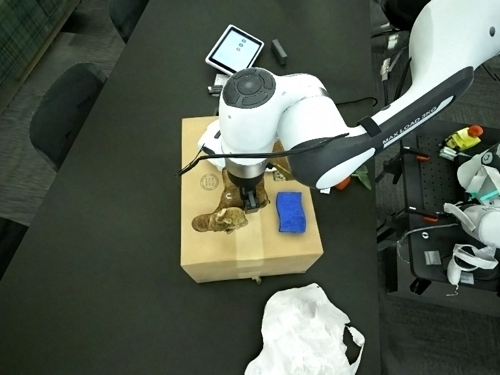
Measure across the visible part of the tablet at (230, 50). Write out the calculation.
True span ≈ 19.3 cm
Edge pixels: (216, 42), (253, 63)
Apparent span = √((253 − 216)² + (63 − 42)²) = 43 px
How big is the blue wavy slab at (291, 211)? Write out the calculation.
True span ≈ 11.0 cm
Edge pixels: (291, 192), (291, 232)
Apparent span = 232 − 192 = 40 px
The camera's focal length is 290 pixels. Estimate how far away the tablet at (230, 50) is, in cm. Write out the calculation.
Distance from the camera = focal length × true span ÷ apparent span = 290 × 19.3 ÷ 43 = 130.2 cm
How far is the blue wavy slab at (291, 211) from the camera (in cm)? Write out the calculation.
Distance from the camera = focal length × true span ÷ apparent span = 290 × 11.0 ÷ 40 = 79.8 cm
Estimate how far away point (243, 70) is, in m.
0.384
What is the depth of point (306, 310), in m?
0.869
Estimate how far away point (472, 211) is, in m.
0.713
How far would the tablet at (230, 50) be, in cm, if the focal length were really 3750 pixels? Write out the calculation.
Distance from the camera = focal length × true span ÷ apparent span = 3750 × 19.3 ÷ 43 = 1683.1 cm
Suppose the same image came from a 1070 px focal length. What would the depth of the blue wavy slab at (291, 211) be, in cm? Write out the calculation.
Distance from the camera = focal length × true span ÷ apparent span = 1070 × 11.0 ÷ 40 = 294.2 cm
